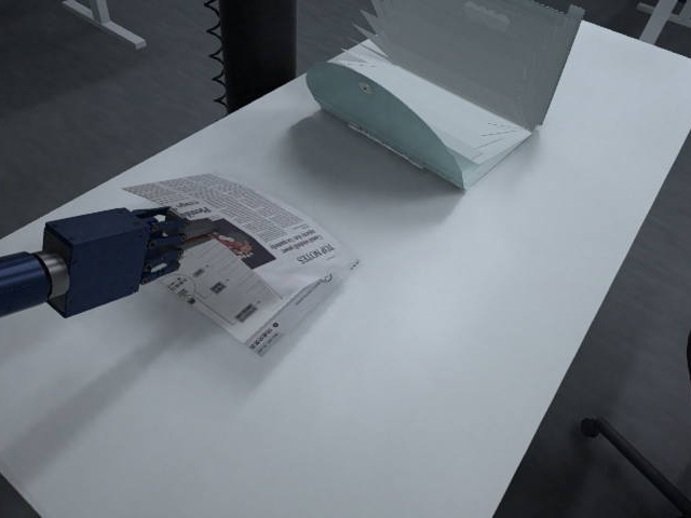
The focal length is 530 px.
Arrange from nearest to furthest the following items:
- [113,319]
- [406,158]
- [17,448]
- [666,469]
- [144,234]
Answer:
[144,234]
[17,448]
[113,319]
[406,158]
[666,469]

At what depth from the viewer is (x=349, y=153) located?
3.083 feet

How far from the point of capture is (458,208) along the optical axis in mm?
868

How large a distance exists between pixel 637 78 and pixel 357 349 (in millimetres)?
1048

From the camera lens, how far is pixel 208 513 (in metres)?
0.522

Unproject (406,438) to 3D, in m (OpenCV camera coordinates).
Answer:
(0.069, 0.202, 0.593)

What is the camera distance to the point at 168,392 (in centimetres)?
60.4

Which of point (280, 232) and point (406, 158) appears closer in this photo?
point (280, 232)

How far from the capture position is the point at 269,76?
110.3 centimetres

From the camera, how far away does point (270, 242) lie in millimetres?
655

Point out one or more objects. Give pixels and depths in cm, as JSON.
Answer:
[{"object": "newspaper sheet", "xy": [276, 251], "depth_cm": 64.6}, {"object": "light teal accordion folder", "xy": [476, 85], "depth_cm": 87.8}]

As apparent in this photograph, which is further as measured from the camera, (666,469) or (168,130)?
(168,130)

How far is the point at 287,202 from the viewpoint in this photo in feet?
2.750

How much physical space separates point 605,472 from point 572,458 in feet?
0.285

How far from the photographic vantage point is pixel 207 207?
0.671 meters

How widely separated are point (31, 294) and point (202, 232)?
0.662ft

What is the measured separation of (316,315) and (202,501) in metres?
0.259

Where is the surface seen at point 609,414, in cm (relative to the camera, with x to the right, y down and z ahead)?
(76.5, 45.2, 152.5)
